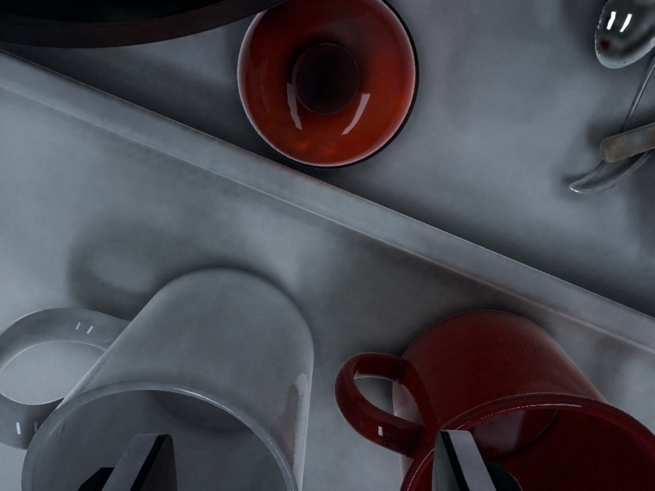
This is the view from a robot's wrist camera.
(1) Before grasping, in my camera's picture, do I need to go up or down to point straight at the wooden handled utensil seen at <631, 144>?
Solution: Up
(2) In the gripper frame, how far must I translate up or down so I'm aligned with point <392, 476>? Use meters.
Solution: Down: 0.108 m
(3) Looking at the gripper, is the wire handled utensil seen at <602, 162> off to its left or its right?
Solution: Right
